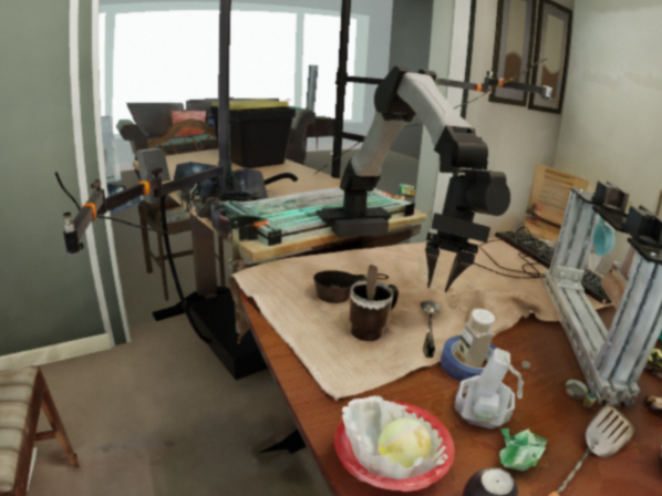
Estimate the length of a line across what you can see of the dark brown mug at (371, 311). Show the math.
Real size ≈ 7.1 cm
Opposite edges: (348, 309), (389, 313)
Size in the image = √((389 - 348)² + (313 - 309)²) = 41 px
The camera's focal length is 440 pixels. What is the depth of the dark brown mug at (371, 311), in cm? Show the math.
Depth = focal length × real size / size in the image = 440 × 7.1 / 41 = 76.2 cm
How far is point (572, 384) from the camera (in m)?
0.69
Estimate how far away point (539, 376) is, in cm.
70.7
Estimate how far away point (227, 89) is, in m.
1.11
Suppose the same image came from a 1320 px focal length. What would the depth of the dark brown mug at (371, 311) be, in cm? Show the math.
Depth = focal length × real size / size in the image = 1320 × 7.1 / 41 = 228.6 cm
